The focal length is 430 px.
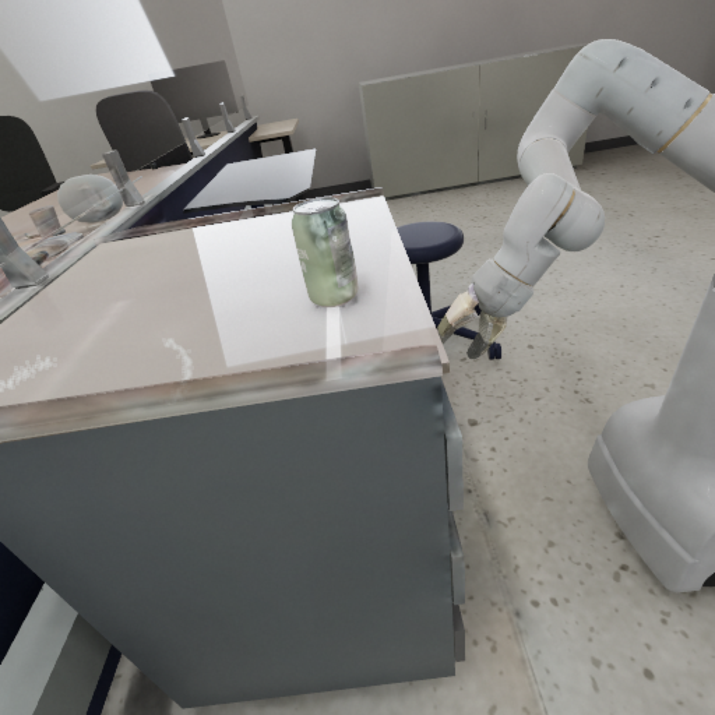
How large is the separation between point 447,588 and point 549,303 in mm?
1718

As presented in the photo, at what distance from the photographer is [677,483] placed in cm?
90.0

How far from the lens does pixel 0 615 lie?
28.69 inches

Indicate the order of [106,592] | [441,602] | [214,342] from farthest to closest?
[441,602] > [106,592] > [214,342]

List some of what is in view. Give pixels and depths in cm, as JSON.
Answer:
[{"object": "can", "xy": [333, 263], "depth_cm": 50.6}]

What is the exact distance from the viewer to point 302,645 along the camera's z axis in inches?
29.62

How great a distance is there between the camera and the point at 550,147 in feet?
2.644

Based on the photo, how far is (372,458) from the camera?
1.617 feet

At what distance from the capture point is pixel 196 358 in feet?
1.630

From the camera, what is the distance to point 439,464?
504mm

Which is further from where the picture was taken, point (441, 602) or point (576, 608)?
point (576, 608)

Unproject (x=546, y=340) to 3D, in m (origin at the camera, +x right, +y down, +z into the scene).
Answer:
(0.805, -0.074, 1.839)

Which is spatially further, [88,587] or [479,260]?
[479,260]

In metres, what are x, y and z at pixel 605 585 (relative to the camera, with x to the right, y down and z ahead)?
(0.587, 0.540, 1.023)

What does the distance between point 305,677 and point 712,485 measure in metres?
0.886

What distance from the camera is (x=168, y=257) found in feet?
2.640

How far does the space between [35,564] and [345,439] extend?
46.7 centimetres

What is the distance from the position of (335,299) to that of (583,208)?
1.266 feet
